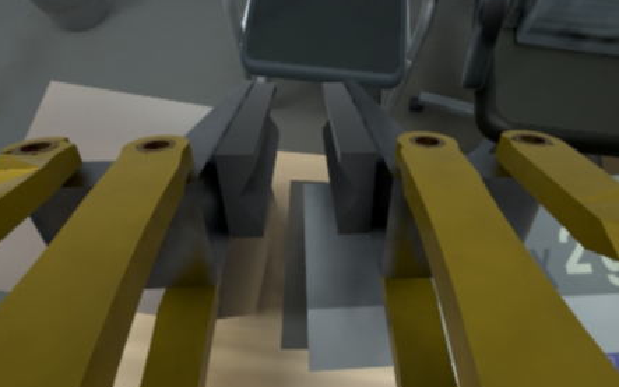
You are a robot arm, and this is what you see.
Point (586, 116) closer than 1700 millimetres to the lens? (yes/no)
Yes.

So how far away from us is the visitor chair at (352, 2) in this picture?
Roughly 921 millimetres.

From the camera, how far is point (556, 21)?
Somewhere near 728 millimetres.

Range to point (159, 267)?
I'd say 62 millimetres.

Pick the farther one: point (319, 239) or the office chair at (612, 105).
The office chair at (612, 105) lies farther out.

